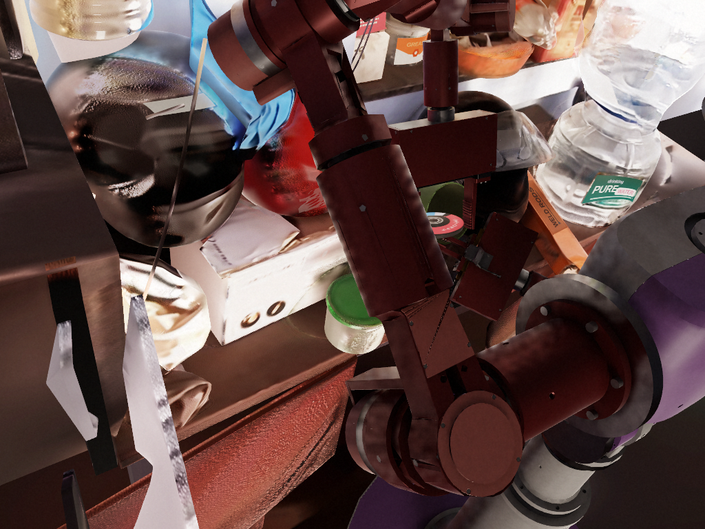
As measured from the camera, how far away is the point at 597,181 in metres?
1.351

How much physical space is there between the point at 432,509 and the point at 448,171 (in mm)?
866

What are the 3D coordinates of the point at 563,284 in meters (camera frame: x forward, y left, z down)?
(0.642, -0.216, 0.020)

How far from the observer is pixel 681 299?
1.916ft

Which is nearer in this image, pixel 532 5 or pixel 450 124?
pixel 450 124

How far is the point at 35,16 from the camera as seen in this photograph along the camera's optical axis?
0.847 m

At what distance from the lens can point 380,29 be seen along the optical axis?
4.128 feet

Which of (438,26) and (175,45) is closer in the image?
(438,26)

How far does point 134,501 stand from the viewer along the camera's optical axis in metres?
1.044

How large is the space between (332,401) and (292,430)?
9.2 cm

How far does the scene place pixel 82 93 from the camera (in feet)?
2.781

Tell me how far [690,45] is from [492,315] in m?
0.650

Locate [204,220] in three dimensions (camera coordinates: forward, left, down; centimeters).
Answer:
(96.4, 22.7, -6.8)

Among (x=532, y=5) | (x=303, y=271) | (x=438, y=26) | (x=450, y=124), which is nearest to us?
(x=438, y=26)

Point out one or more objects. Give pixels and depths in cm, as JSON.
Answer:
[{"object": "orange basket", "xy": [478, 68], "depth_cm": 139.8}, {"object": "white clothes", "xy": [146, 384], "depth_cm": 66.7}, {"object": "white papers", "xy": [228, 243], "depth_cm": 99.3}]

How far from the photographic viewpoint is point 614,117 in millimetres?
1312

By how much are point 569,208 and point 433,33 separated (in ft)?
2.448

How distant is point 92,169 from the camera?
2.815ft
